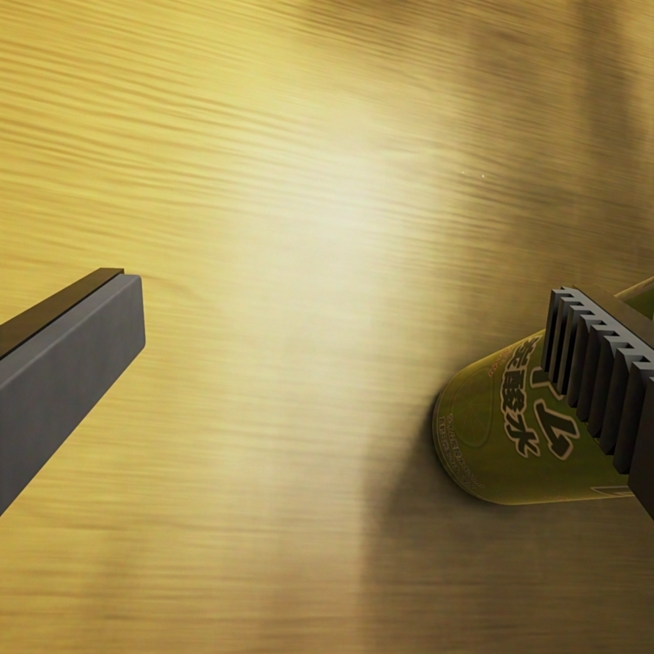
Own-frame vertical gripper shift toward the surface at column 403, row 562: down
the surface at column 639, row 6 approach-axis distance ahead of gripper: 38.9 centimetres
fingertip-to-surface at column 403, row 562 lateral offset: 2.5 centimetres right
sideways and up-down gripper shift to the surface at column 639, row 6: 19.2 centimetres right, 9.3 centimetres up
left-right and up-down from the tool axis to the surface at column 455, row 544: 4.9 centimetres right, 15.1 centimetres down
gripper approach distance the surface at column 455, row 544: 14.7 centimetres
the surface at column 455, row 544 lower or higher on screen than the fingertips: lower
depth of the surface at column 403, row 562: 27.4 centimetres
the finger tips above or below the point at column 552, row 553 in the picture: above
